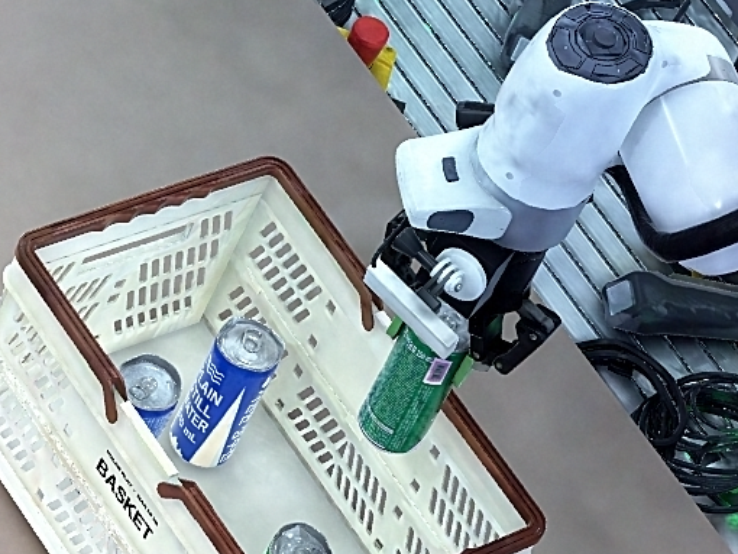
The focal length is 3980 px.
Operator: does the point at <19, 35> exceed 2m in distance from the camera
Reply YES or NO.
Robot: YES.
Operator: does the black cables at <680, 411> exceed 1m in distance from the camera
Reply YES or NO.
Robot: YES.
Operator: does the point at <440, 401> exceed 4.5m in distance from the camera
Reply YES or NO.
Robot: NO.
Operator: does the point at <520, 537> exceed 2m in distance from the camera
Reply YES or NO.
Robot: YES.
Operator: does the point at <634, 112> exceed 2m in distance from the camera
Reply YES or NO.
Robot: YES.
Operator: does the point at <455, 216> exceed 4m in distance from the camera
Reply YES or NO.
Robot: NO.
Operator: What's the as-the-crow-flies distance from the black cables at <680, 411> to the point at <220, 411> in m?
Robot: Roughly 0.54m.
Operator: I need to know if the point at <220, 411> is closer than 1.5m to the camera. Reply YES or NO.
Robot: NO.
